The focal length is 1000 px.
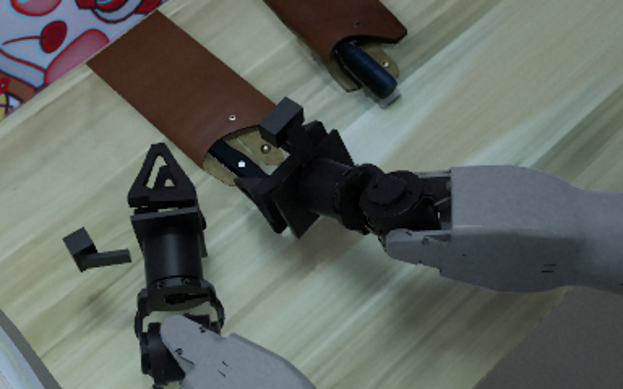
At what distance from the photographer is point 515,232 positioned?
893 mm

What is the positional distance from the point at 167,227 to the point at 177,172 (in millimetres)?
59

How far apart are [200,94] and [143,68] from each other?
82 millimetres

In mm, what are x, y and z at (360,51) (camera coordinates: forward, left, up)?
(1186, -59, 172)

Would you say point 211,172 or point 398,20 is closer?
point 211,172

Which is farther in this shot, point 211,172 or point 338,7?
point 338,7

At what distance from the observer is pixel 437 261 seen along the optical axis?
0.926 metres

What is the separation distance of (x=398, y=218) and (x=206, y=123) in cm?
33.7

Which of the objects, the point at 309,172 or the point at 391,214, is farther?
the point at 309,172

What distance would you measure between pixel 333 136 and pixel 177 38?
0.987 ft

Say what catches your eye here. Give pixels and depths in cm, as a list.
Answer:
- brown leather blade guard (158, 89): 118.8 cm
- cleaver (236, 164): 113.6 cm

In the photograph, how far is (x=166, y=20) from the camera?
1243mm

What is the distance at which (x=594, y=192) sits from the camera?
3.097ft

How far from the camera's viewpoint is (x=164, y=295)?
3.178 feet

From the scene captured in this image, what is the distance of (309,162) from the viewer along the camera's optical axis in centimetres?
102.0

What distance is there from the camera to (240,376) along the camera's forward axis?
0.883 meters

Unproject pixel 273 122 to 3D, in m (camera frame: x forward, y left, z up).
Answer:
(0.969, 0.037, 0.070)

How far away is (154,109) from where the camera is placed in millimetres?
1176
